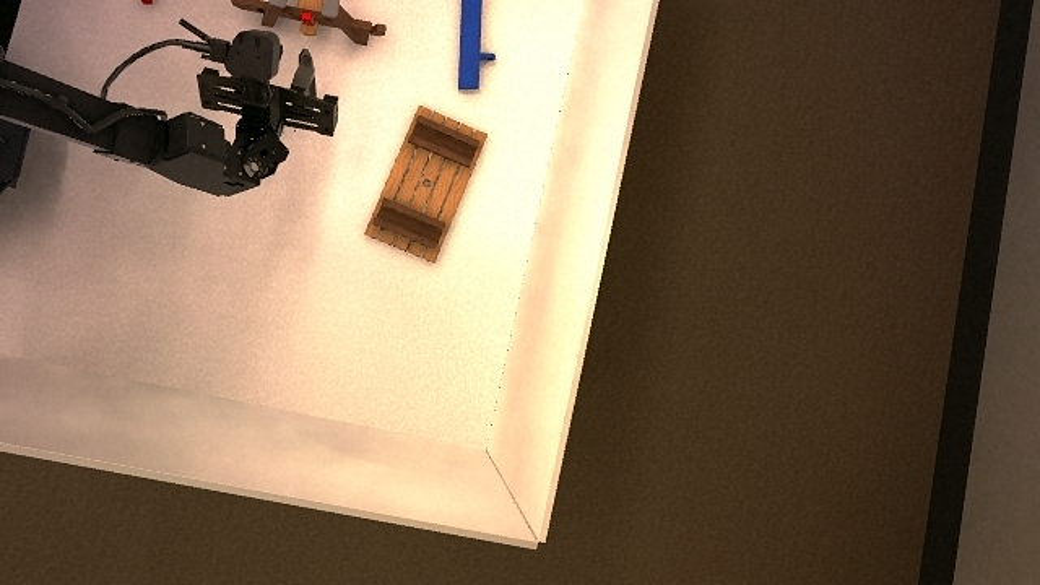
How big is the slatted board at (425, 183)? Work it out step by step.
Physical size ≈ 19.0 cm
Edges: (399, 248), (453, 118)
Apparent size = √((453 - 399)² + (248 - 118)²) = 141 px
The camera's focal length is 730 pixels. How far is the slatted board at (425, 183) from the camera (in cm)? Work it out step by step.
Distance from the camera = focal length × physical size / apparent size = 730 × 19.0 / 141 = 98.4 cm
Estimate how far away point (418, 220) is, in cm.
97.6
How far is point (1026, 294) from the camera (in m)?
1.685
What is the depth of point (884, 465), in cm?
183.4
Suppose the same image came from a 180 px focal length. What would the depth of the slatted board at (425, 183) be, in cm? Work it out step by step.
Distance from the camera = focal length × physical size / apparent size = 180 × 19.0 / 141 = 24.3 cm
